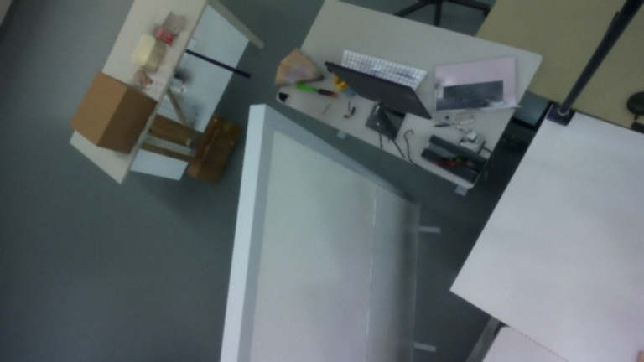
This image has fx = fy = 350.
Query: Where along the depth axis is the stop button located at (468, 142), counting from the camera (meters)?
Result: That's 1.38 m.
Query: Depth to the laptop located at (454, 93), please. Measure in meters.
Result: Looks like 1.46 m.
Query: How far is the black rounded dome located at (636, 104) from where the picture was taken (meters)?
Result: It's about 1.22 m away.
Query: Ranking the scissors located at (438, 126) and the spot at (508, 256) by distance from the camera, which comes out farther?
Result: The scissors located at (438, 126) is farther.
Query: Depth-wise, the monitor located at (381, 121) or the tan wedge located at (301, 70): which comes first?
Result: Pretty sure it's the monitor.
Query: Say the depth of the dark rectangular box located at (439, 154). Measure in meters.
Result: It's roughly 1.42 m from the lens.
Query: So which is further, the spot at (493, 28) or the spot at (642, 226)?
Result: It would be the spot at (493, 28).
